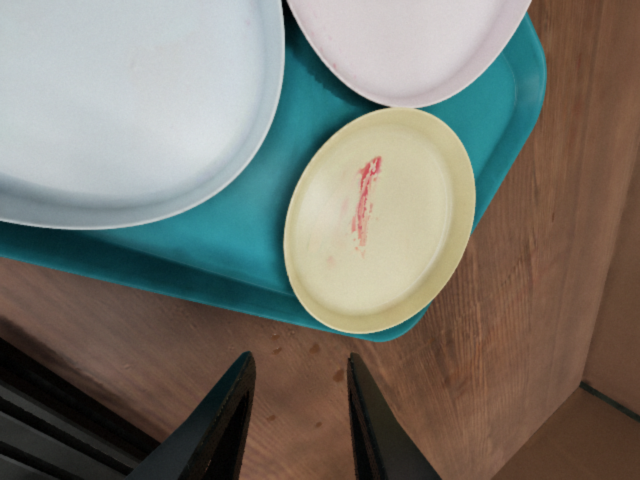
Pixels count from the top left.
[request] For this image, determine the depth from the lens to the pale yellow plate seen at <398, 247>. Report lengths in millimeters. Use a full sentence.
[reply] The pale yellow plate seen at <398, 247> sits 212mm from the camera.
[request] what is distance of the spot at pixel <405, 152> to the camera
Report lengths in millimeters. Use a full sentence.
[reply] As far as I can tell, the spot at pixel <405, 152> is 186mm from the camera.
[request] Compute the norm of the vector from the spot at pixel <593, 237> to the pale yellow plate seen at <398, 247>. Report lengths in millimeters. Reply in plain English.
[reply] Straight-line distance, the spot at pixel <593, 237> to the pale yellow plate seen at <398, 247>: 440mm.
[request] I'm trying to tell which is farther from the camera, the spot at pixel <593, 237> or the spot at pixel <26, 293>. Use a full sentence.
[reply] Of the pair the spot at pixel <593, 237> and the spot at pixel <26, 293>, the one farther out is the spot at pixel <593, 237>.
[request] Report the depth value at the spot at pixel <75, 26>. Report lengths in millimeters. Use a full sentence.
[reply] Looking through the camera, the spot at pixel <75, 26> is about 100mm away.
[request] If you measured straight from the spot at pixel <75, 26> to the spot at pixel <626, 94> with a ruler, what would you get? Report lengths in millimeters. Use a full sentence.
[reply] The estimated distance from the spot at pixel <626, 94> to the spot at pixel <75, 26> is 566mm.
